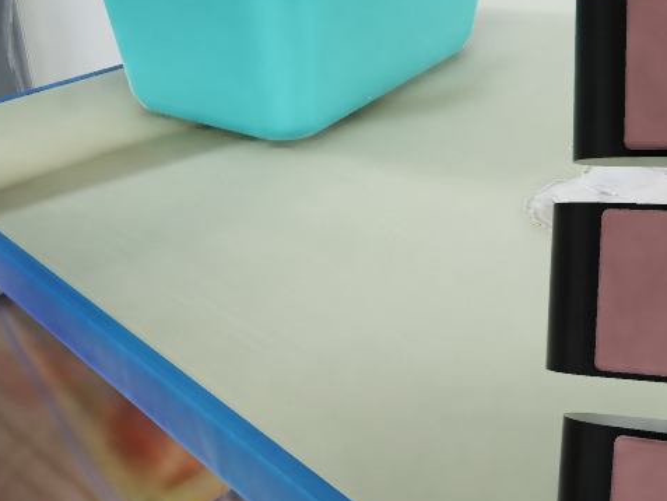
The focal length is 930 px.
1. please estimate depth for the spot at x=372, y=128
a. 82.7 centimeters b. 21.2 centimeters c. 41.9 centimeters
c
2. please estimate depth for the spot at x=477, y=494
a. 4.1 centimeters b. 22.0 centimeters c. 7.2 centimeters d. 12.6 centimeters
b
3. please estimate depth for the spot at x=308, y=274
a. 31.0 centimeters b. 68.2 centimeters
a
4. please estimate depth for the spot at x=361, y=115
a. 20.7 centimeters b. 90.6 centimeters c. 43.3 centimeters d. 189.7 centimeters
c
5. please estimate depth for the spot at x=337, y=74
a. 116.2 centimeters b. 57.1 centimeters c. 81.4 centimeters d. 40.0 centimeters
d
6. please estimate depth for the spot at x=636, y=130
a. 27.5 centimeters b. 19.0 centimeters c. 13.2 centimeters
c
